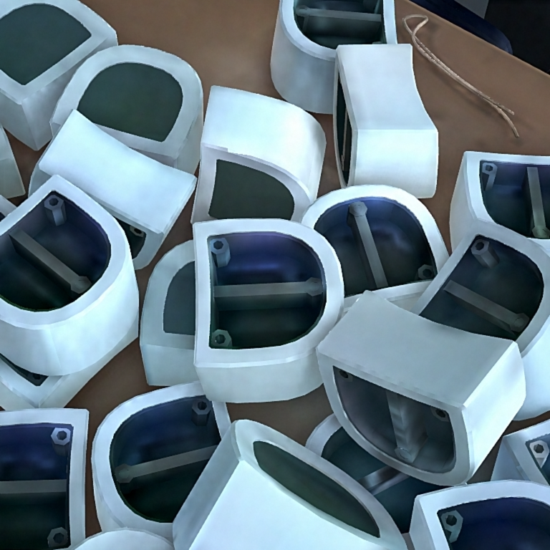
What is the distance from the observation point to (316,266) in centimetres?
29.8

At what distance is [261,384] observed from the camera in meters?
0.29

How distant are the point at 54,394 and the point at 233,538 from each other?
91mm

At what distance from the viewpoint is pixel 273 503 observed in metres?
0.24

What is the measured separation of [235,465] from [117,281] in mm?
74

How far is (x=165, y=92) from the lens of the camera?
14.40 inches

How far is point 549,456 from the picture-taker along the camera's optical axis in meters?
0.31

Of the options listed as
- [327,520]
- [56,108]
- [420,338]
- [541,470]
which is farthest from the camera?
[56,108]

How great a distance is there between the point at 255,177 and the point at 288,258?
0.04 meters

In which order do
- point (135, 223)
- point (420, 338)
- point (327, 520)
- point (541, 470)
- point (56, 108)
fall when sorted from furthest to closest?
1. point (56, 108)
2. point (135, 223)
3. point (541, 470)
4. point (420, 338)
5. point (327, 520)

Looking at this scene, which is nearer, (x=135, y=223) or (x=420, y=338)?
(x=420, y=338)

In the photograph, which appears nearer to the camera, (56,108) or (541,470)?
(541,470)

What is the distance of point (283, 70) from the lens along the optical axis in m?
0.39

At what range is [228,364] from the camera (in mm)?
282

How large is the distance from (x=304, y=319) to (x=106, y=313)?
0.06 metres

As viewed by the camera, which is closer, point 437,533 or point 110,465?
point 437,533

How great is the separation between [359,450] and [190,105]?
132 millimetres

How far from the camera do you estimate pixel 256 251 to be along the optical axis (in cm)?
30.8

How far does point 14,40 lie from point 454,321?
18.5 cm

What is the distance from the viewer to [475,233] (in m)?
0.32

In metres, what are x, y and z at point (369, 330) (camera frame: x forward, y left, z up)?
(0.280, -0.025, -0.015)

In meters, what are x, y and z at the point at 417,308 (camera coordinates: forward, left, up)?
(0.317, -0.042, -0.010)

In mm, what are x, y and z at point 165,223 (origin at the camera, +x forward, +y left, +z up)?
(329, 34, 16)
